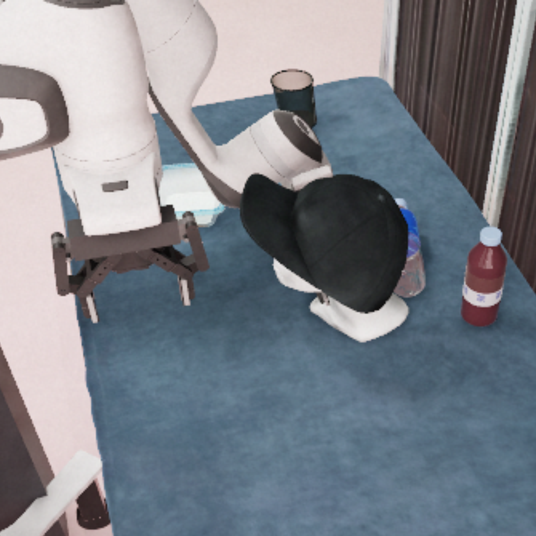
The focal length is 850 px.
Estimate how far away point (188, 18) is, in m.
1.130
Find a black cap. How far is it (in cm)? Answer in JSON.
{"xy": [324, 226], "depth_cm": 109.7}
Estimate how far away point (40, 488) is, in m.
1.679
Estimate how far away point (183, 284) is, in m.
0.867
